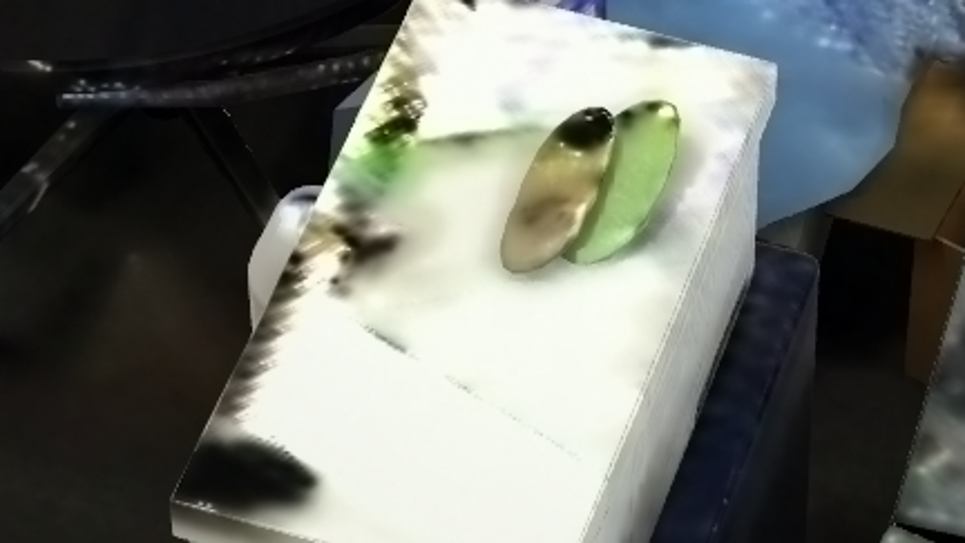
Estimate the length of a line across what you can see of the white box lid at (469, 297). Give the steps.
True size: about 29.7 cm
Edge pixels: (303, 228), (663, 378)
Size in pixels = sqrt((663 - 303)^2 + (378 - 228)^2) = 390 px
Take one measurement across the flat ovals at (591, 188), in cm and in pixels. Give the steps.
True size: about 9.8 cm
Edge pixels: (533, 159), (649, 217)
Size in pixels = sqrt((649 - 533)^2 + (217 - 159)^2) = 130 px
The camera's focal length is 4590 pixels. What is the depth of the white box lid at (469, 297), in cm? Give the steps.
Distance = focal length * true size / size in pixels = 4590 * 29.7 / 390 = 349.5 cm
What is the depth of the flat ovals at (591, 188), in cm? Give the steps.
Distance = focal length * true size / size in pixels = 4590 * 9.8 / 130 = 346.0 cm
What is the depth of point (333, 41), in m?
4.76
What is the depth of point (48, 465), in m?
4.51
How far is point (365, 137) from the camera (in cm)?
345.2
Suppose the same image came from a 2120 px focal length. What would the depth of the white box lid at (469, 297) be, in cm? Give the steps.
Distance = focal length * true size / size in pixels = 2120 * 29.7 / 390 = 161.4 cm
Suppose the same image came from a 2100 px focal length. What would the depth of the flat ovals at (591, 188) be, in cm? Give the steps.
Distance = focal length * true size / size in pixels = 2100 * 9.8 / 130 = 158.3 cm
